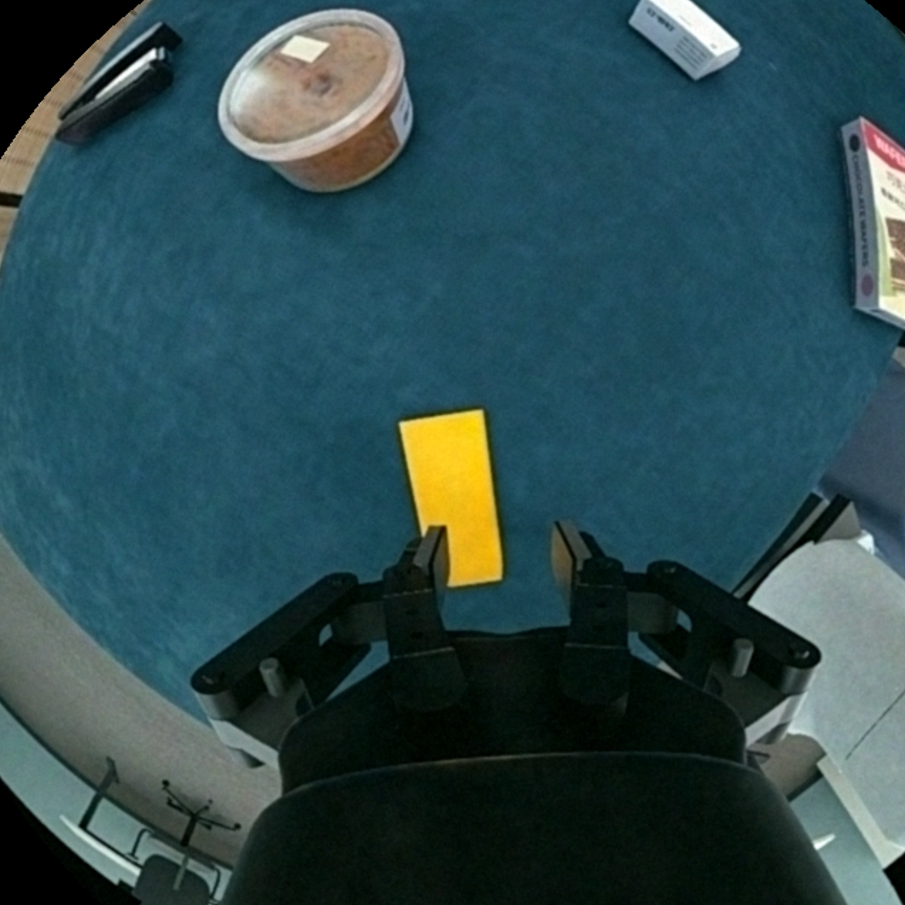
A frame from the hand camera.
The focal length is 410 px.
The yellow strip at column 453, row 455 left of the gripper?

Yes.

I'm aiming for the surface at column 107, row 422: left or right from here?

left

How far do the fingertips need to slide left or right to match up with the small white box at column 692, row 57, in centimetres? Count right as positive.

11.5

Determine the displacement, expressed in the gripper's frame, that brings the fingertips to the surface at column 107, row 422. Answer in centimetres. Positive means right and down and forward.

(-27.7, -5.5, 5.8)

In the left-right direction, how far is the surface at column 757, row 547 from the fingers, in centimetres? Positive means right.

19.1

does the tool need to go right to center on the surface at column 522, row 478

Yes.

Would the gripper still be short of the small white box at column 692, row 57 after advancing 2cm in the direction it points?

Yes.

